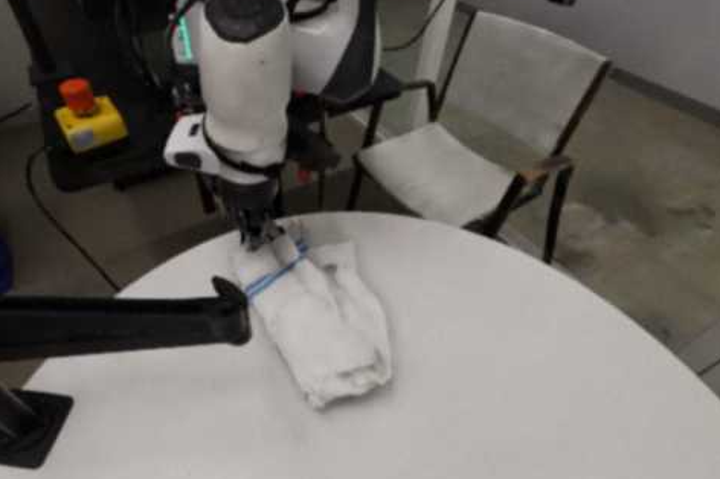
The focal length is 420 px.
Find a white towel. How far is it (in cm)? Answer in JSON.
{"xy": [353, 337], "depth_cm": 51.2}
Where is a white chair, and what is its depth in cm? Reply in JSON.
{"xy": [453, 186], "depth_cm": 125.2}
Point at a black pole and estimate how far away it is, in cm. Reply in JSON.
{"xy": [32, 435], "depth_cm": 46.6}
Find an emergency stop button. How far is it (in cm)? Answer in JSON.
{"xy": [80, 90], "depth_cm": 55.1}
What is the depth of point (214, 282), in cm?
34.1
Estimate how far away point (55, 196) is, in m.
1.775
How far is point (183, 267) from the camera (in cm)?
65.1
